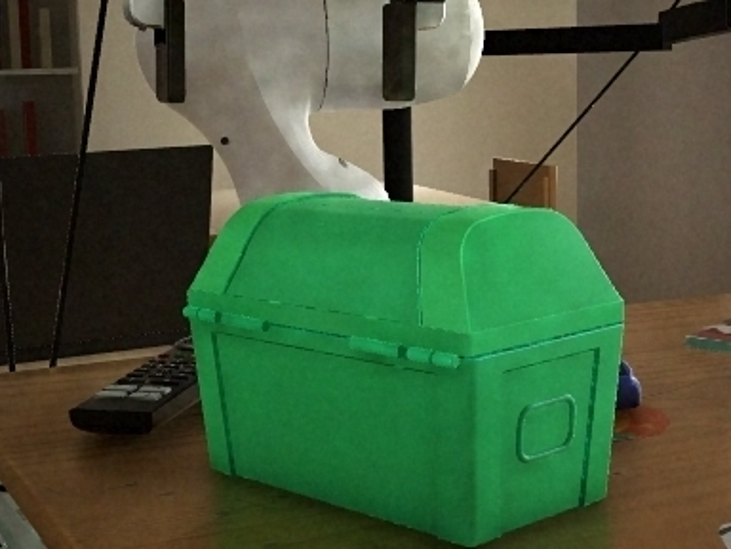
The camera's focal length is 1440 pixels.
In camera coordinates, the black remote control at (x=153, y=405) has a depth of 577 mm.
The distance between the lens and the spot at (x=651, y=467) is 519 mm.
The spot at (x=267, y=466) appears at a camera distance of 504 mm.
The photo places the spot at (x=14, y=325) at a depth of 1769 mm.
The spot at (x=589, y=460) lies at a distance from the spot at (x=14, y=325) of about 1393 mm.
